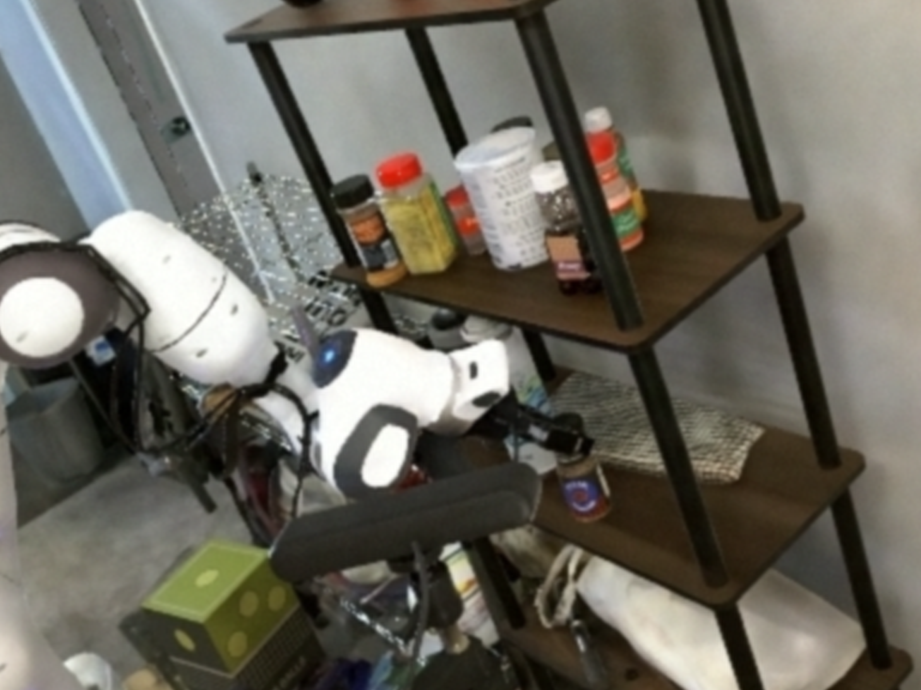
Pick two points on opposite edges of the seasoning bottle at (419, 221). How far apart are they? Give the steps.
Physical size ≈ 12.3 cm
Opposite edges: (404, 184), (440, 273)
Size in the image = √((440 − 404)² + (273 − 184)²) = 96 px
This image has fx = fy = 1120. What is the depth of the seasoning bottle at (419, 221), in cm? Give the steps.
Depth = focal length × physical size ÷ size in the image = 1120 × 12.3 ÷ 96 = 143.5 cm
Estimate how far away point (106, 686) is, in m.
1.450
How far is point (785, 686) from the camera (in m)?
1.452
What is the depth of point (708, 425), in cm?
151.7
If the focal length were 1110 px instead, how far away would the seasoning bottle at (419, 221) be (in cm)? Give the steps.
Depth = focal length × physical size ÷ size in the image = 1110 × 12.3 ÷ 96 = 142.2 cm
